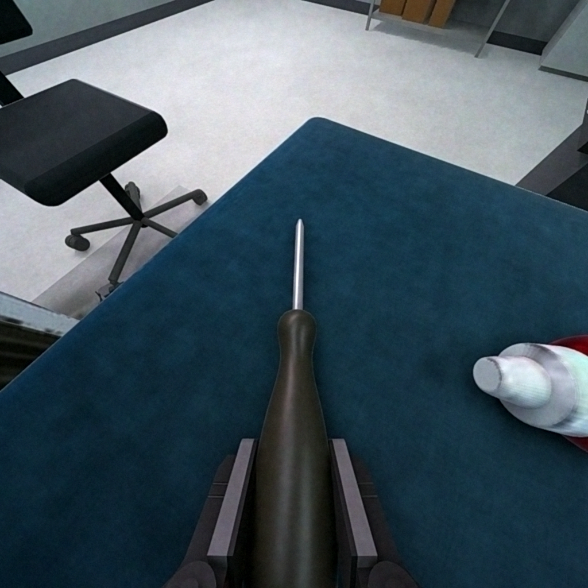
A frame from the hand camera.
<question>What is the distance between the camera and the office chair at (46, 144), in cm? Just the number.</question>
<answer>57.4</answer>
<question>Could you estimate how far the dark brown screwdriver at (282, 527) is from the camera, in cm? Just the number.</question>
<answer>6.4</answer>
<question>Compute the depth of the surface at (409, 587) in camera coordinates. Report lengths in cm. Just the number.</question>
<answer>4.8</answer>
